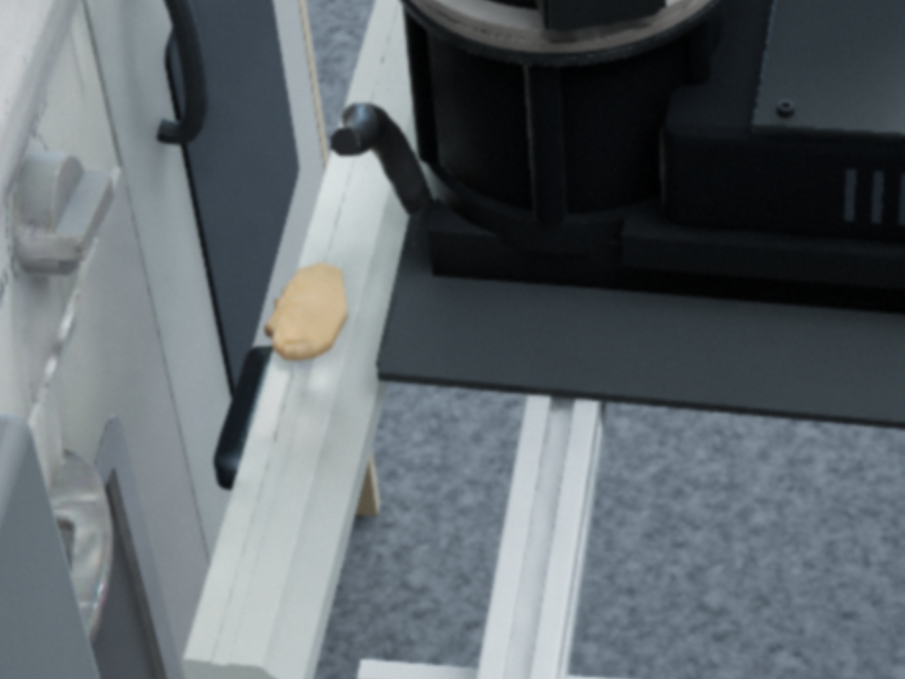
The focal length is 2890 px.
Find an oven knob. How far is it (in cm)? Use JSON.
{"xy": [55, 179], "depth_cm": 93.3}
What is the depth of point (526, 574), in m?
0.747
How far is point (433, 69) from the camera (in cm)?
77.7
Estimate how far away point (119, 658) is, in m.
1.088
